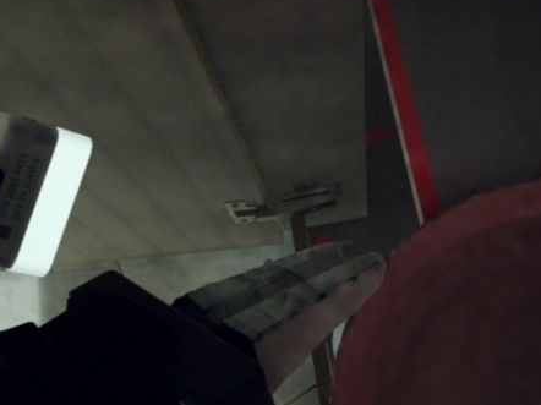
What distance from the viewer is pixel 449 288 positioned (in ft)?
0.946

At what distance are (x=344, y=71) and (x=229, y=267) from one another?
422 mm

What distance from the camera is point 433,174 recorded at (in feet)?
1.022

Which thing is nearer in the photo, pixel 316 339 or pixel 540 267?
pixel 316 339

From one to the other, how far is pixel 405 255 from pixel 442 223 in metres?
0.021

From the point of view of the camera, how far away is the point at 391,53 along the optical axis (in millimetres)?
336

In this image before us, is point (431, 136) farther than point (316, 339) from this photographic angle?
Yes

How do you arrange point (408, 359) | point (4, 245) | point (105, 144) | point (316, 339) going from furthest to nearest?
point (105, 144), point (408, 359), point (316, 339), point (4, 245)

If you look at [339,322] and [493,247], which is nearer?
[339,322]

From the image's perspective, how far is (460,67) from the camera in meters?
0.328

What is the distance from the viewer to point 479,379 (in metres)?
0.273

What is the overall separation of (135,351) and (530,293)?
0.177 meters

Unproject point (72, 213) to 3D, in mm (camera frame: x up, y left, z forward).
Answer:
(-11, 195, 633)

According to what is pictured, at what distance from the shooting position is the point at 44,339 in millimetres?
188

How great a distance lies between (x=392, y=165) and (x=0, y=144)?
2.116 ft

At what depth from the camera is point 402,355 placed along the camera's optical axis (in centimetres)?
28.1

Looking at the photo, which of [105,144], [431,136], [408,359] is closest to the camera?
[408,359]

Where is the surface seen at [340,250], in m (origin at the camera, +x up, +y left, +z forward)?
(-0.020, -0.029, 0.268)

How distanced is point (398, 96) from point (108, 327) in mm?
199

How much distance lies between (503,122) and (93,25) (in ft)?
0.726

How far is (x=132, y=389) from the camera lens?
18.9cm

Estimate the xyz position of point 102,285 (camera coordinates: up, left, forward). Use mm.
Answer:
(-32, 65, 247)

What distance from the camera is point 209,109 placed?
0.454 meters
